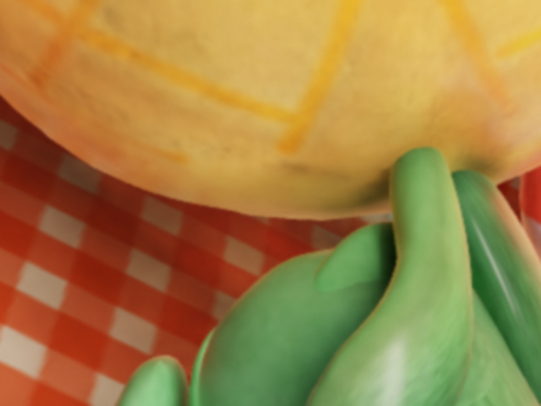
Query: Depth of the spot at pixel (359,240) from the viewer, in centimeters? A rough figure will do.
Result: That's 14 cm.
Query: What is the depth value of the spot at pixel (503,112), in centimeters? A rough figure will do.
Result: Its depth is about 14 cm.
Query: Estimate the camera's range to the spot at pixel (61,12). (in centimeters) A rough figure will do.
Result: I'd say 13 cm.
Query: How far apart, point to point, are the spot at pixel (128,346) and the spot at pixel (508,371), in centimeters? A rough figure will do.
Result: Looks like 6 cm.
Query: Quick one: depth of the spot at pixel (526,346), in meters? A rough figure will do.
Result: 0.14 m or so.
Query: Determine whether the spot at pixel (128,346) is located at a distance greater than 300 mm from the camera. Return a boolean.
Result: false
